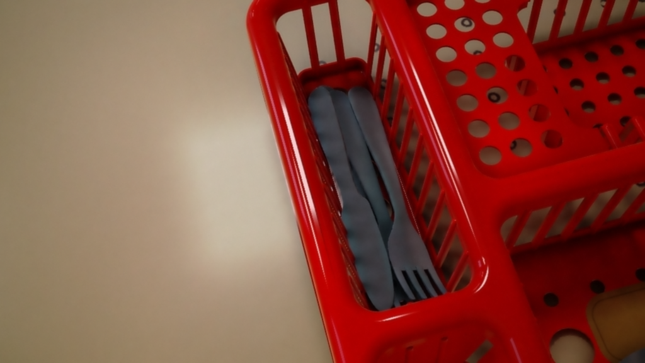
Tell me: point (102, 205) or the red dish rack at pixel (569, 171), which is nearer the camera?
red dish rack at pixel (569, 171)
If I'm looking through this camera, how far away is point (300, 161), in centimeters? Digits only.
33.3
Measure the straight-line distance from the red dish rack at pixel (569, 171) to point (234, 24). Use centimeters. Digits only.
24.1
